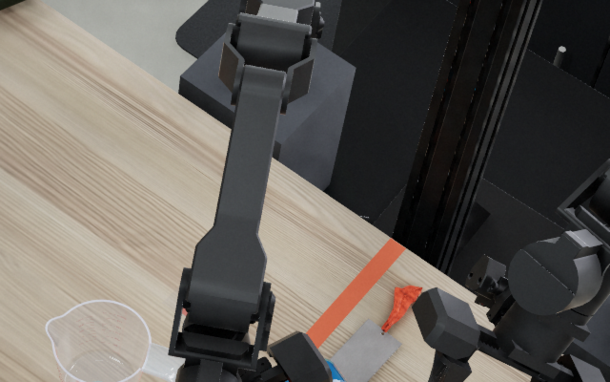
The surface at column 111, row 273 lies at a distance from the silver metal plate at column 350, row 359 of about 0.8 ft.
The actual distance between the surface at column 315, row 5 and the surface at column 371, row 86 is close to 1.3 ft.
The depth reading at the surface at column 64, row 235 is 6.3 ft.
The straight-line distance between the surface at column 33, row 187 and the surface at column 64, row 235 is 0.2 ft.
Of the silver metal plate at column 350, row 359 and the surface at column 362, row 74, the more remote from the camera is the surface at column 362, row 74.
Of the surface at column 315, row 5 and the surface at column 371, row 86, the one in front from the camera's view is the surface at column 315, row 5.
